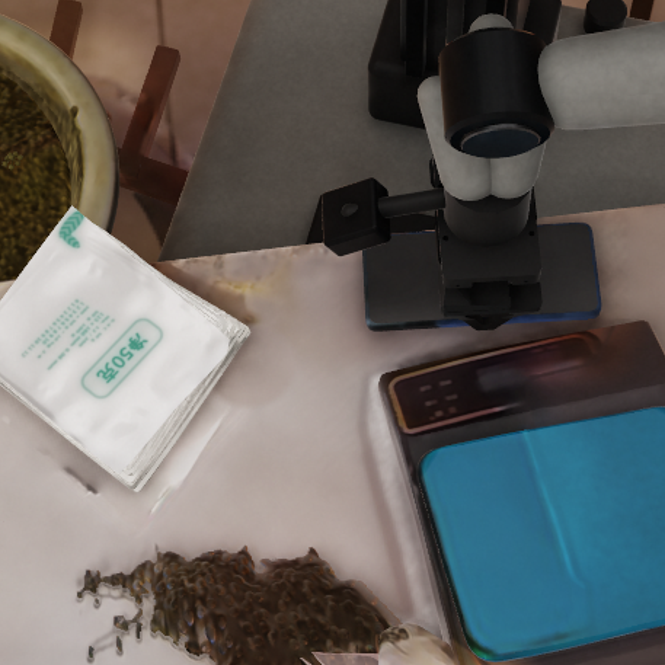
Measured from the camera, the white bag at (106, 338) is 109.7cm away.
In camera coordinates, point (614, 115) has a depth of 89.8cm.
From where the picture was taken, point (336, 309) is about 115.0cm away.
Ranking point (329, 58) and point (61, 303) by depth, the farther comes out as point (329, 58).
Looking through the camera, point (454, 421) is about 105.7cm away.
The depth of point (217, 624) is 103.7cm.
In this image, the depth of point (472, 397) is roughly 107.1cm.
